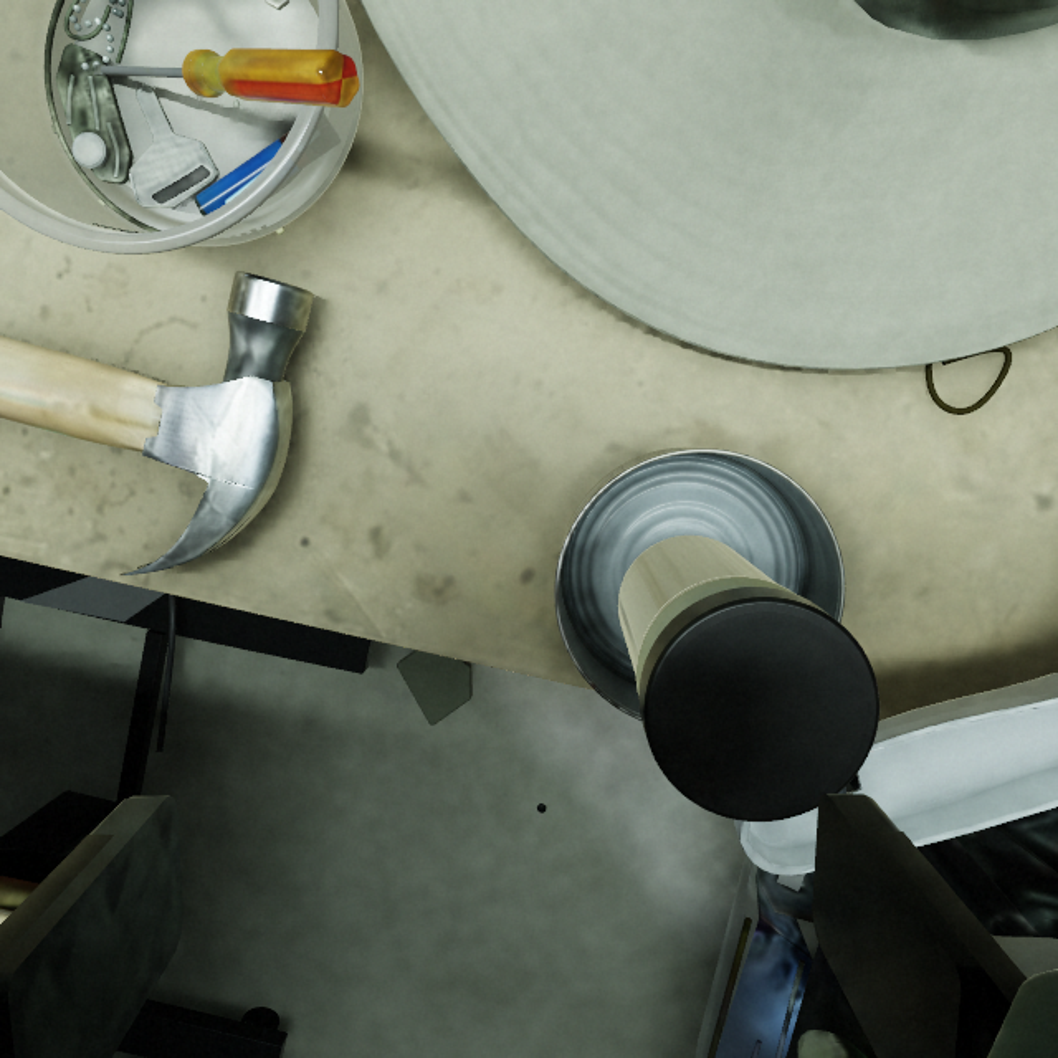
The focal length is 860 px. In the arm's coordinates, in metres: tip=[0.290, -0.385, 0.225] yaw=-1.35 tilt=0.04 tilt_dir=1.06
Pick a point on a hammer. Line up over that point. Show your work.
Hammer: pixel (266, 321)
Where the gripper would land: (532, 588)
Error right in the picture ≈ -0.079 m
Error up in the picture ≈ 0.086 m
Picture right, in the arm's axes = (cos(yaw), sin(yaw)) = (cos(-1.35), sin(-1.35)) = (0.219, -0.976)
Picture up, in the arm's axes = (-sin(yaw), cos(yaw)) = (0.976, 0.219)
Move = error right × picture right + error up × picture up = -0.079 × (0.219, -0.976) + 0.086 × (0.976, 0.219) = (0.067, 0.096) m
Goal = tip + move = (0.290, -0.385) + (0.067, 0.096) = (0.357, -0.289) m
Length of the move = √(0.067² + 0.096²) = 0.117 m
Lined up before moving (within 0.02 m)? 0.117 ≥ 0.02, so no
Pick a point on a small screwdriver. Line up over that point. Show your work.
Small screwdriver: pixel (207, 66)
Where the gripper would land: (532, 588)
Error right in the picture ≈ -0.082 m
Error up in the picture ≈ 0.146 m
Picture right, in the arm's axes = (cos(yaw), sin(yaw)) = (cos(-1.35), sin(-1.35)) = (0.219, -0.976)
Picture up, in the arm's axes = (-sin(yaw), cos(yaw)) = (0.976, 0.219)
Move = error right × picture right + error up × picture up = -0.082 × (0.219, -0.976) + 0.146 × (0.976, 0.219) = (0.125, 0.112) m
Goal = tip + move = (0.290, -0.385) + (0.125, 0.112) = (0.415, -0.273) m
Length of the move = √(0.125² + 0.112²) = 0.168 m
Lined up before moving (within 0.02 m)? 0.168 ≥ 0.02, so no
